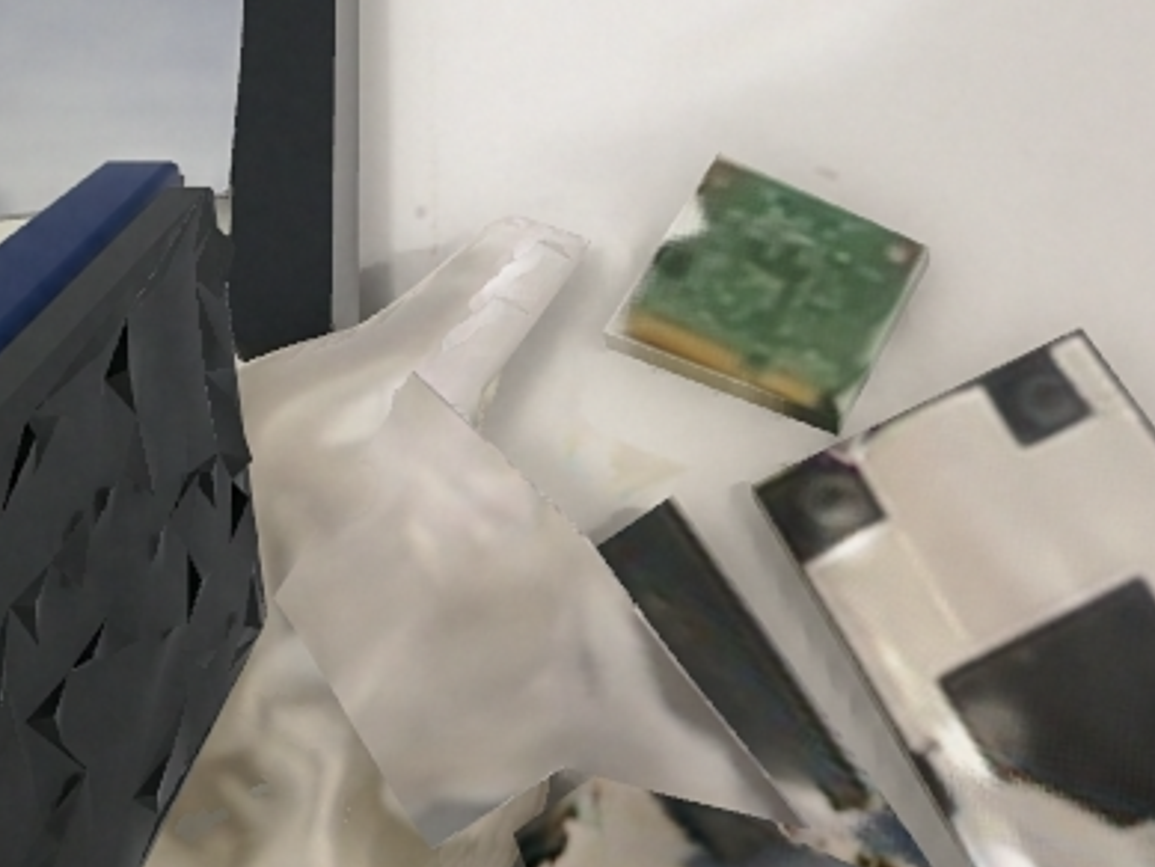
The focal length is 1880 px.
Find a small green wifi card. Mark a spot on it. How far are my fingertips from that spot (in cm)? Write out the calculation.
Where the fingertips would meet: at (722, 409), depth ≈ 9.8 cm
Small green wifi card: at (752, 307), depth ≈ 20.9 cm
Ahead = object depth − fingertip depth = 20.9 − 9.8 = 11.1 cm
Right of the fingertips ≈ -0.1 cm
Down from the fingertips ≈ -0.6 cm
Total distance = √(ahead² + right² + down²) = √(11.1² + (-0.1)² + (-0.6)²) = 11.1 cm
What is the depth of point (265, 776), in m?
0.166
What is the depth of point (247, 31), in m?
0.218
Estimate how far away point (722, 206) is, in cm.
21.6
